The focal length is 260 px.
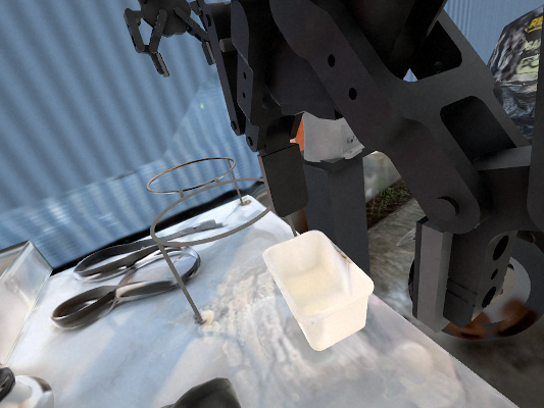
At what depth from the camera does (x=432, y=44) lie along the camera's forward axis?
0.207 feet

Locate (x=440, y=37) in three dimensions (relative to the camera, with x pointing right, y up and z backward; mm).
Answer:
(41, 40, -61)

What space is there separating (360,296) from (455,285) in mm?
202

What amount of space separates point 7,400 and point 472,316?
1.340ft

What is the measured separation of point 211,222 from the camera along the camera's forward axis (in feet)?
1.830

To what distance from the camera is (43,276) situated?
20.35 inches

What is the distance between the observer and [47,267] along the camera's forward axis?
1.775 feet

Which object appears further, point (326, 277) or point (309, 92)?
point (326, 277)

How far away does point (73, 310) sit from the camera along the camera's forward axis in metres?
0.424

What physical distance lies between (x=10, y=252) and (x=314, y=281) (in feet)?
1.844

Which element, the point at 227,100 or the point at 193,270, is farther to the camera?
the point at 193,270

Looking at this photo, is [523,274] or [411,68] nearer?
[411,68]

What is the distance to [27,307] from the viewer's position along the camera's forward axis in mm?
445

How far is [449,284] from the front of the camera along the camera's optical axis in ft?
0.209

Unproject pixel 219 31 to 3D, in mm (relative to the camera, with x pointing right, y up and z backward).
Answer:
(-22, 76, -118)

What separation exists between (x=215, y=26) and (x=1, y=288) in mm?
511

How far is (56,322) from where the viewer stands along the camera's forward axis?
15.41 inches

